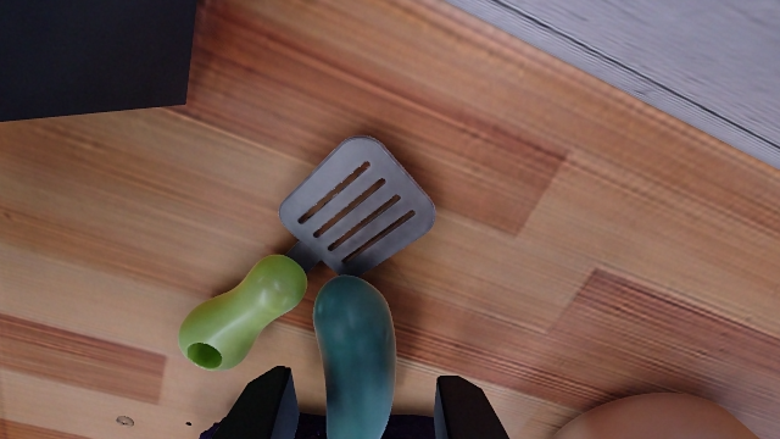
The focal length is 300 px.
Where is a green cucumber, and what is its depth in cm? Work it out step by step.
Pixel: (358, 379)
Edge pixels: (321, 361), (395, 352)
Size in pixels = sqrt((395 - 321)^2 + (361 - 352)^2) = 75 px
Real size ≈ 2.2 cm
Distance from the camera = focal length * real size / size in pixels = 300 * 2.2 / 75 = 8.8 cm
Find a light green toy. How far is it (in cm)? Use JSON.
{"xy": [271, 292], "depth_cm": 8.3}
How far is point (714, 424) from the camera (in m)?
0.110
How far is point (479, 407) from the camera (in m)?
0.083
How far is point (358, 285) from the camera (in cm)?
8.5
